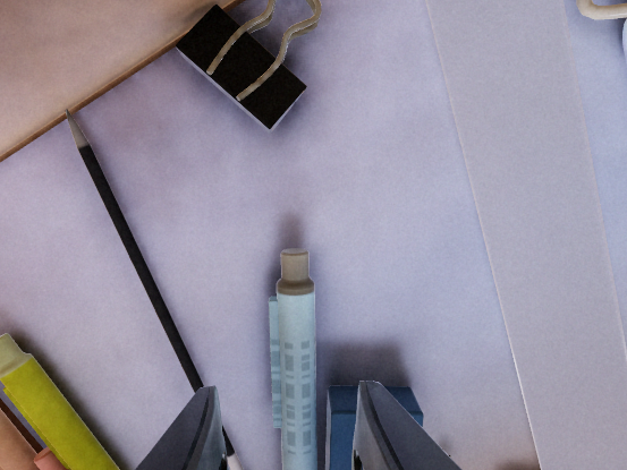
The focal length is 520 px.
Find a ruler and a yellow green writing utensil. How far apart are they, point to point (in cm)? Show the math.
Ruler: pixel (509, 33), depth ≈ 11.5 cm
Yellow green writing utensil: pixel (91, 468), depth ≈ 13.9 cm
Gap in the image plane ≈ 14.6 cm
Depth gap = 13.9 - 11.5 = 2.4 cm
Total distance = √(gap in the image plane² + depth gap²) = √(14.6² + 2.4²) = 14.8 cm
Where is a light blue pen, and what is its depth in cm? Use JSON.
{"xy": [301, 413], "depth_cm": 13.3}
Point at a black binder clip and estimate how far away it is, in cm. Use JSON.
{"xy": [209, 48], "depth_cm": 11.0}
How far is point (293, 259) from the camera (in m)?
0.123
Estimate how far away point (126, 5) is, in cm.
8.6
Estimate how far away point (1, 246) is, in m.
0.132
